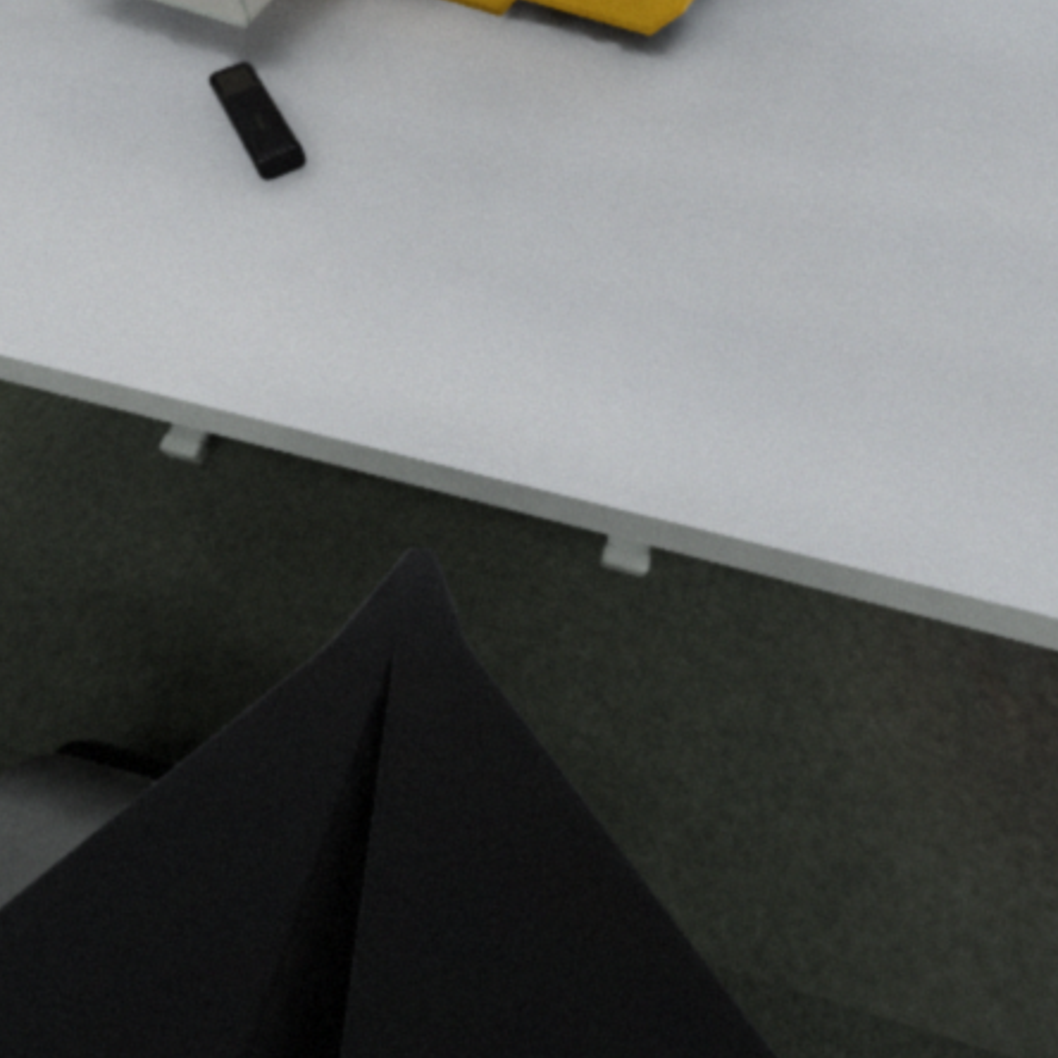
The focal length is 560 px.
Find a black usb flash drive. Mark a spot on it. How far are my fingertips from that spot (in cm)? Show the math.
Where the fingertips would meet: pixel (422, 577), depth ≈ 9.6 cm
Black usb flash drive: pixel (282, 158), depth ≈ 19.8 cm
Ahead = object depth − fingertip depth = 19.8 − 9.6 = 10.2 cm
Right of the fingertips ≈ -5.7 cm
Down from the fingertips ≈ -12.9 cm
Straight-line distance = √(ahead² + right² + down²) = √(10.2² + (-5.7)² + (-12.9)²) = 17.4 cm
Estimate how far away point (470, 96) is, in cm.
22.0
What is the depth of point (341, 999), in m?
0.062
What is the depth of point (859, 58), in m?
0.222
